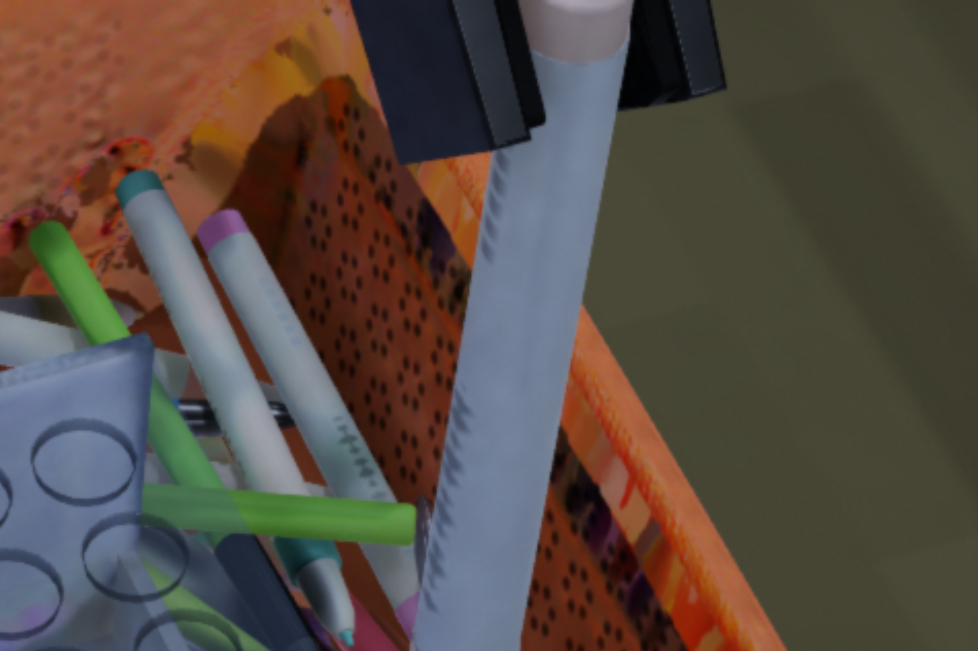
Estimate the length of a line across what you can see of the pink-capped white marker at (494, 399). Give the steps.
Physical size ≈ 1.1 cm
Endpoints: (453, 392), (561, 411)
Size in the image = √((561 - 453)² + (411 - 392)²) = 110 px
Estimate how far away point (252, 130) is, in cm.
99.2
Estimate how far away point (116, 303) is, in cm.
101.4
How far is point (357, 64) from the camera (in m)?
0.96
